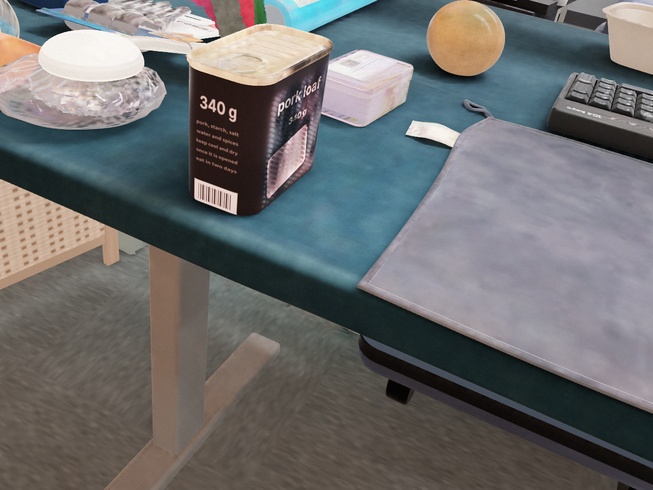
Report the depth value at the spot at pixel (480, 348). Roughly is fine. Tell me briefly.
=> Approximately 31 cm.
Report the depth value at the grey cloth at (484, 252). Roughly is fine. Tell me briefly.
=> Approximately 36 cm.
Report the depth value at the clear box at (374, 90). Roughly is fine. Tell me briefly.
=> Approximately 48 cm.
